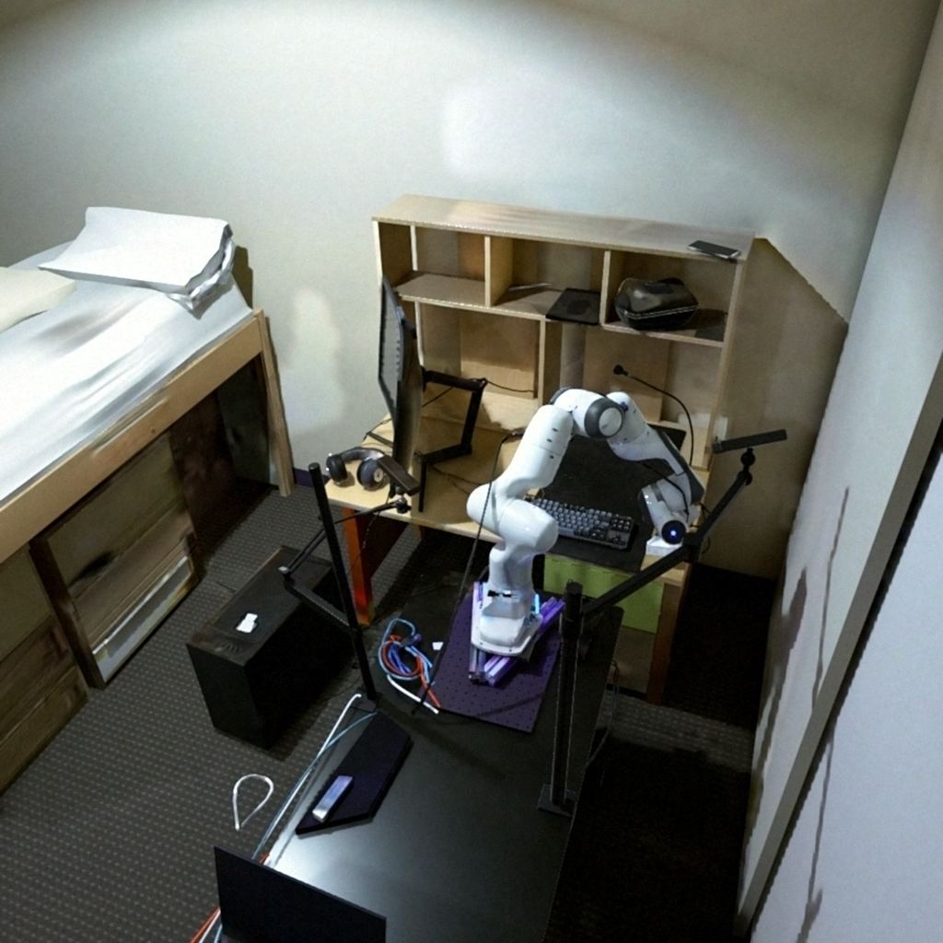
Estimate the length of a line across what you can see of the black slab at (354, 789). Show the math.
True size: about 29.0 cm
Endpoints: (328, 827), (399, 725)
Size in the image = sqrt((399 - 328)^2 + (827 - 725)^2) = 124 px
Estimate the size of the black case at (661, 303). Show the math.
True size: about 26.3 cm
Endpoints: (614, 305), (698, 303)
Size in the image = sqrt((698 - 614)^2 + (305 - 303)^2) = 84 px
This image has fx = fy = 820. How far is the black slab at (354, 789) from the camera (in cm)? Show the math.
Depth = focal length * true size / size in the image = 820 * 29.0 / 124 = 191.8 cm
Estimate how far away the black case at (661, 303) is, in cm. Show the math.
Depth = focal length * true size / size in the image = 820 * 26.3 / 84 = 256.7 cm
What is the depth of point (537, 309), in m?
2.784
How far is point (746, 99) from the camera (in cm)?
242.3
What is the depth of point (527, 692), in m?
2.109
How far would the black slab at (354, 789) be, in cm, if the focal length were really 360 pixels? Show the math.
Depth = focal length * true size / size in the image = 360 * 29.0 / 124 = 84.2 cm
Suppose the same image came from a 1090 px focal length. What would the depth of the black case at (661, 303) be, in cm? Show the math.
Depth = focal length * true size / size in the image = 1090 * 26.3 / 84 = 341.3 cm
